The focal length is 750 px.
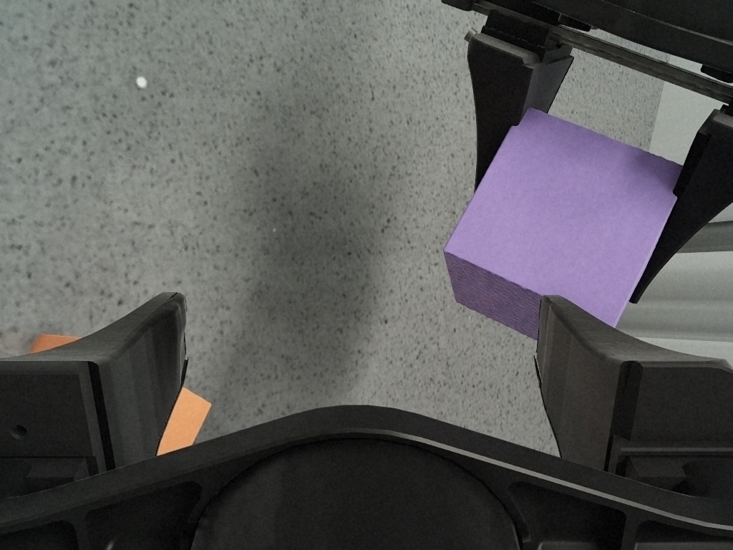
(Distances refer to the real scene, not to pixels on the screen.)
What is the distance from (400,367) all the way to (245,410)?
128 millimetres

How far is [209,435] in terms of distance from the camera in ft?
1.290

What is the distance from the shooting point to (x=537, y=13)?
26.3 cm

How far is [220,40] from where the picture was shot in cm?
40.2

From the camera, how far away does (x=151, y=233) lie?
14.60 inches

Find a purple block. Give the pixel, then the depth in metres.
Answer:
(569,193), 0.251 metres

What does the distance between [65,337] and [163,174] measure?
102mm

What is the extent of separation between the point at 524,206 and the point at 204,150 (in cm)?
20.2

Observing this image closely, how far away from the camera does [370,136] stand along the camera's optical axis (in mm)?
483

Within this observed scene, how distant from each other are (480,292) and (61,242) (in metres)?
0.191

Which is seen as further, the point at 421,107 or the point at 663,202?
the point at 421,107

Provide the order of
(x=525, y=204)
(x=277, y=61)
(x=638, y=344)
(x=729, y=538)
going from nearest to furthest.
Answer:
(x=729, y=538), (x=638, y=344), (x=525, y=204), (x=277, y=61)

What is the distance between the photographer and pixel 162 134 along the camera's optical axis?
376 mm

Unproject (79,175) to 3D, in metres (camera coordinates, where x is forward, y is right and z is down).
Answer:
(0.345, -0.132, -0.046)

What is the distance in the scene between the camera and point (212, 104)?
0.398 m

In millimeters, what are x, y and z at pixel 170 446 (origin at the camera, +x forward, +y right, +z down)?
(309, -80, 70)

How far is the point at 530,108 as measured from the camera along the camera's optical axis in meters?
0.263

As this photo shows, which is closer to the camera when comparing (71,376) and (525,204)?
(71,376)
